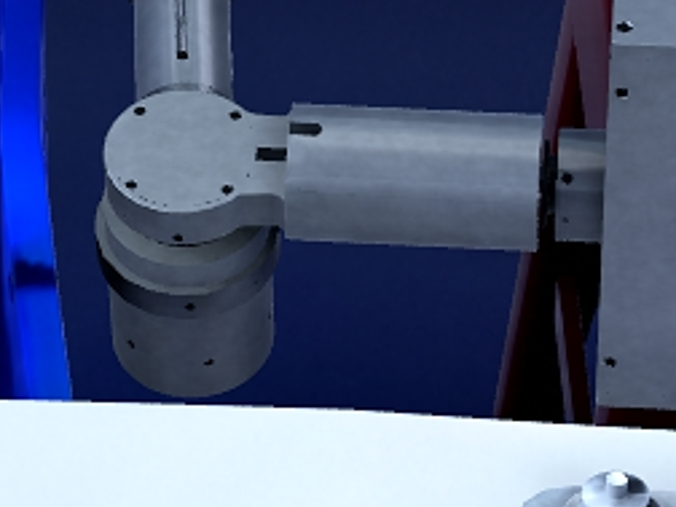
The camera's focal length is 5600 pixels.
* **range to the point at 1,366:** 2.59 metres.
* **sensor-to-point at 452,344 distance:** 3.17 metres.
* **the point at 607,468 observed depth:** 1.58 metres.
* **the point at 524,33 camera range:** 3.39 metres.
* **depth reading for the point at 336,317:** 3.18 metres.
